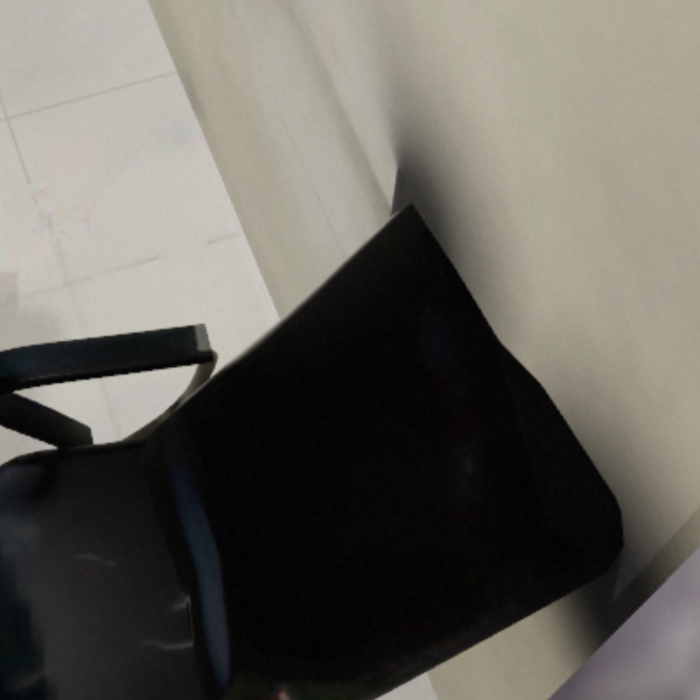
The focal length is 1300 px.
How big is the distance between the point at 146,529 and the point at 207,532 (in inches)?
6.34

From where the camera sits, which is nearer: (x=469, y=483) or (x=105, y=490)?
(x=469, y=483)

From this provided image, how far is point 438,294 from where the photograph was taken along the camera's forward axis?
1.446 m

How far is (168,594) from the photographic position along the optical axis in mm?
1835

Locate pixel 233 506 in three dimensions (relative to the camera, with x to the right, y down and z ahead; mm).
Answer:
(-155, 209, 1714)

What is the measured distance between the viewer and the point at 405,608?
4.673ft

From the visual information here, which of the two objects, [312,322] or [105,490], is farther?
[105,490]

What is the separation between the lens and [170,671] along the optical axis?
178.5 centimetres

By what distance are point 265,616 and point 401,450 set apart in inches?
12.64

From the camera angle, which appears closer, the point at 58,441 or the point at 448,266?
the point at 448,266

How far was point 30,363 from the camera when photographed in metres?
1.749

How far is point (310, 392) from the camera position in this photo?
1.626m

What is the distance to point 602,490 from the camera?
120.5cm

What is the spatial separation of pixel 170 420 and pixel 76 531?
0.223 m

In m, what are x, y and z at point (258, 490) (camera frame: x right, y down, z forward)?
(-0.120, 0.184, 1.683)

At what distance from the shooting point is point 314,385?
5.321 feet

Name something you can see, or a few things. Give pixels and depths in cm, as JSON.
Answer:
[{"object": "black office chair", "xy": [347, 513], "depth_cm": 154.5}]

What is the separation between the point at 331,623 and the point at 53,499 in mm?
551
